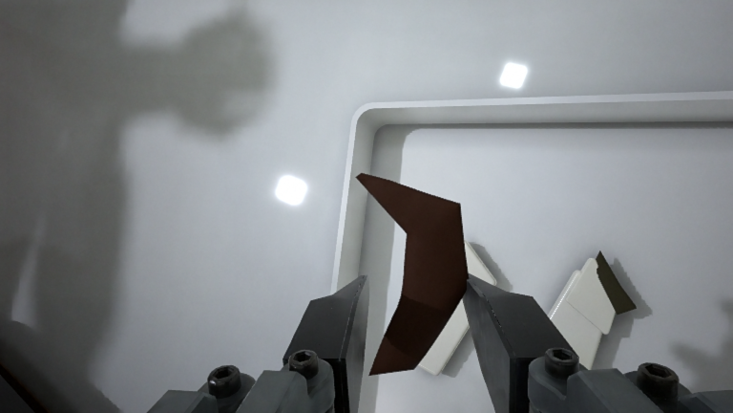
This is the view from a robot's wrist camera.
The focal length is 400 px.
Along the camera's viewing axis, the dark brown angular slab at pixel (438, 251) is 117 mm out.
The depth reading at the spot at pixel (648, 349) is 248 mm.
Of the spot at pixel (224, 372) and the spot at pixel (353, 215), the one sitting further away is the spot at pixel (353, 215).
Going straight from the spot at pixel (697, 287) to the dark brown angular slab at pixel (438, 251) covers 223 mm.
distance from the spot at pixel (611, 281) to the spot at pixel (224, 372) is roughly 249 mm
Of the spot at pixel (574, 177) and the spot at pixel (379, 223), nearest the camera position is the spot at pixel (574, 177).
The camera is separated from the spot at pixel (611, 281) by 245 mm.
